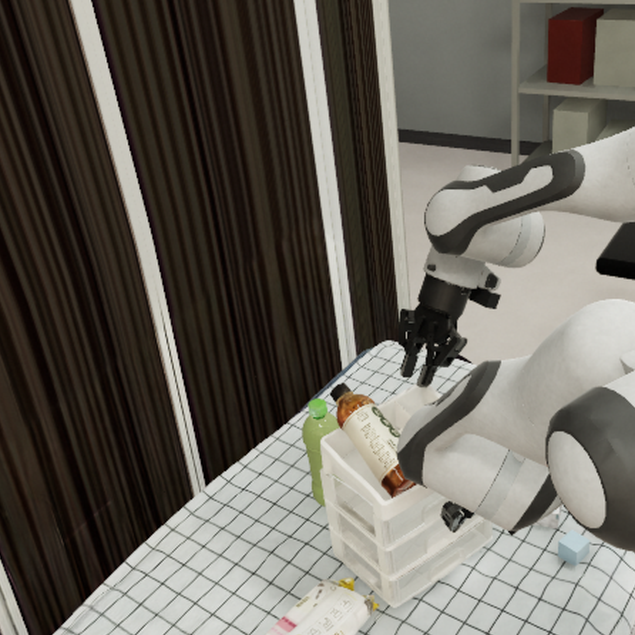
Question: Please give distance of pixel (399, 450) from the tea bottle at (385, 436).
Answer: In the real scene, pixel (399, 450) and the tea bottle at (385, 436) are separated by 0.26 m, point to point.

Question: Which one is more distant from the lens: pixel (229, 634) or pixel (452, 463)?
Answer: Seen from the camera, of pixel (229, 634) and pixel (452, 463) the further one is pixel (229, 634).

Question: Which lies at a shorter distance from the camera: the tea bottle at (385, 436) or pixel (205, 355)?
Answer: Looking at the tea bottle at (385, 436) and pixel (205, 355), what sits nearer the lens is the tea bottle at (385, 436).

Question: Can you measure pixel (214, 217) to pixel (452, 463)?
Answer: distance from pixel (214, 217) to pixel (452, 463) is roughly 0.97 m

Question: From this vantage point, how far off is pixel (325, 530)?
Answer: The camera sees pixel (325, 530) at a depth of 1.42 m.

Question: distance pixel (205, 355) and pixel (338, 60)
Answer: Measured in 3D, the distance from pixel (205, 355) to pixel (338, 60) is 0.73 m.

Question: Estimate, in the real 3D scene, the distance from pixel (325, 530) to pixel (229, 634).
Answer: distance from pixel (325, 530) to pixel (229, 634) is roughly 0.25 m

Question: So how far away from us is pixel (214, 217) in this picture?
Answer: Looking through the camera, pixel (214, 217) is about 1.72 m away.

